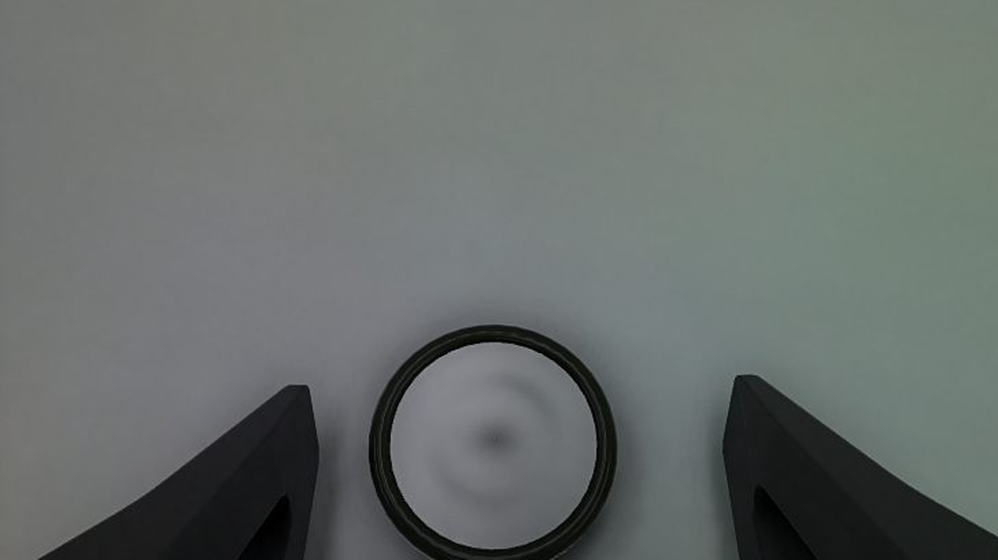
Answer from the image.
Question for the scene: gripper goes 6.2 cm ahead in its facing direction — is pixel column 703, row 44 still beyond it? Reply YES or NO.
YES
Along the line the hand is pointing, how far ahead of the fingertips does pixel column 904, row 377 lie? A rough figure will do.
2 cm
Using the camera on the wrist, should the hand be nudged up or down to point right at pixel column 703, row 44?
up
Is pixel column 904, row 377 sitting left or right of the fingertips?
right
